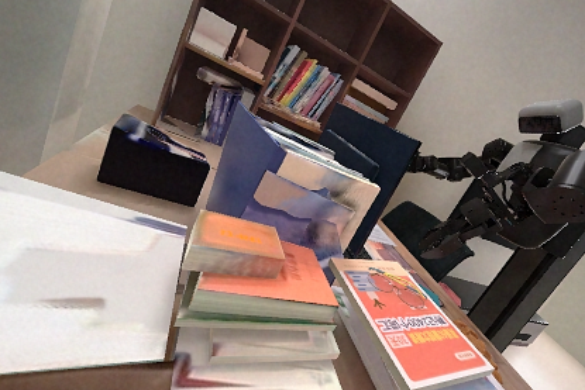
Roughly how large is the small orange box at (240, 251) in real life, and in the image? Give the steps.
Physical size: about 12.4 cm
Edges: (190, 239), (284, 262)
Size in pixels = sqrt((284 - 190)^2 + (262 - 239)^2) = 97 px
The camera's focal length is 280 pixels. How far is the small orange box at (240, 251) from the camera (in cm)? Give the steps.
Distance = focal length * physical size / size in pixels = 280 * 12.4 / 97 = 35.8 cm
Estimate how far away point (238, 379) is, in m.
0.33
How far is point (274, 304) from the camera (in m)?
0.36
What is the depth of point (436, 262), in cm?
116.4
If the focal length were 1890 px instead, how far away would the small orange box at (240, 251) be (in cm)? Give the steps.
Distance = focal length * physical size / size in pixels = 1890 * 12.4 / 97 = 241.6 cm
